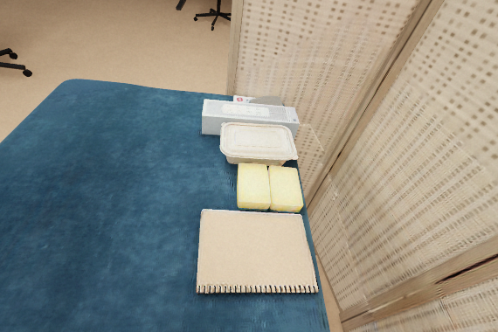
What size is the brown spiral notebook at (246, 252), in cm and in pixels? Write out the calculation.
True size ≈ 20.7 cm
Endpoints: (198, 252), (310, 252)
Size in pixels = 310 - 198 = 112 px
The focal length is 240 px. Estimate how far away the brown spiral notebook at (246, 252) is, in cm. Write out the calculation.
Depth = focal length · true size / size in pixels = 240 · 20.7 / 112 = 44.4 cm
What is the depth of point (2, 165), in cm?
52.3
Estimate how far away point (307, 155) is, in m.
0.97
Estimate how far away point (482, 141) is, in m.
0.51
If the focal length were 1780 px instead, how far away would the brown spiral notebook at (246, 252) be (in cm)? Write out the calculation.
Depth = focal length · true size / size in pixels = 1780 · 20.7 / 112 = 329.0 cm
